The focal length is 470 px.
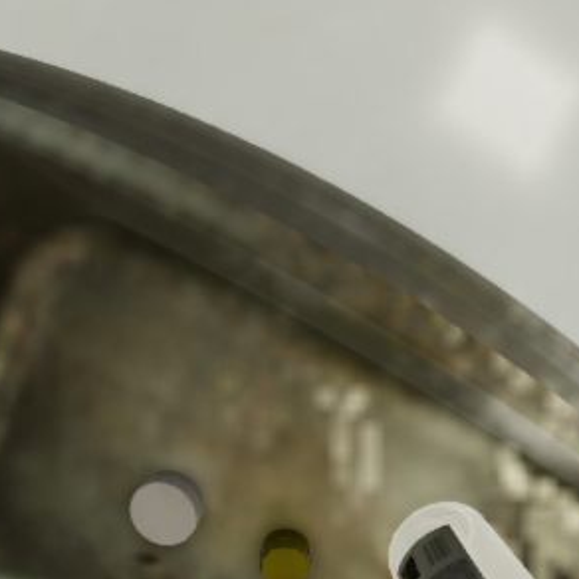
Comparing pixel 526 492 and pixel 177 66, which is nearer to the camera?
pixel 177 66

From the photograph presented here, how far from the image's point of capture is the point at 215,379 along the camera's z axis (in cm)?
25.8

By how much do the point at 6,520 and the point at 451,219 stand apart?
333mm

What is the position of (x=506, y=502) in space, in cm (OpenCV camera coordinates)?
(13.6, 12.6, 24.7)

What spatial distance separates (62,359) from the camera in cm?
26.0

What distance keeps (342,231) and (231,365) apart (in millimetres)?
190

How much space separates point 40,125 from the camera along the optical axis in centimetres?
9.4

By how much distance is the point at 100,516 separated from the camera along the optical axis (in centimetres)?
25.5

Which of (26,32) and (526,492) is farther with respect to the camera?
(526,492)

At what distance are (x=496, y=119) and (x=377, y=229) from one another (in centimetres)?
2.6

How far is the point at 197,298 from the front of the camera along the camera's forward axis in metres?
0.258

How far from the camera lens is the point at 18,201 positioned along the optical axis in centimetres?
19.9

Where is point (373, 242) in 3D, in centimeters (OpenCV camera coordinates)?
(1.4, -0.8, 7.6)

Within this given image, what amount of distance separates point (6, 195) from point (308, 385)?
0.603 ft

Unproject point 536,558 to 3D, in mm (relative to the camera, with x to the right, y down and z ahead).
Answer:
(168, 170, 245)

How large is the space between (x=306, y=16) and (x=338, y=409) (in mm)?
218

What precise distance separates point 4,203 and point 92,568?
23.3 cm

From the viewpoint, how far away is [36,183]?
0.595ft

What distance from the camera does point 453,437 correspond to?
0.814 feet

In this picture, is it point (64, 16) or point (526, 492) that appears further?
point (526, 492)

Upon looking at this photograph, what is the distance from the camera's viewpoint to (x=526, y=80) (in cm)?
6.5
